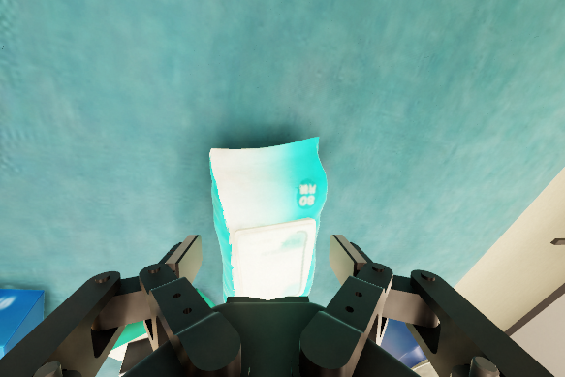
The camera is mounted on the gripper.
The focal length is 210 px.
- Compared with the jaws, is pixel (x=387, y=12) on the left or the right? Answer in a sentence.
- Aligning the TCP with pixel (x=387, y=12) requires a shift to the right.
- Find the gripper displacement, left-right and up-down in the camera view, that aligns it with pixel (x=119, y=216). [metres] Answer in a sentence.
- To center pixel (x=119, y=216) on the tool axis, the gripper moves 0.127 m to the left and 0.006 m up.
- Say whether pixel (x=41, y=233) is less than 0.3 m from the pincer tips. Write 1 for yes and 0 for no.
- 1
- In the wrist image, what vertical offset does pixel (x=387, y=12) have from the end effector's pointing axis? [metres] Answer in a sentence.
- The end-effector-frame vertical offset from the gripper line to pixel (x=387, y=12) comes out to 0.166 m up.
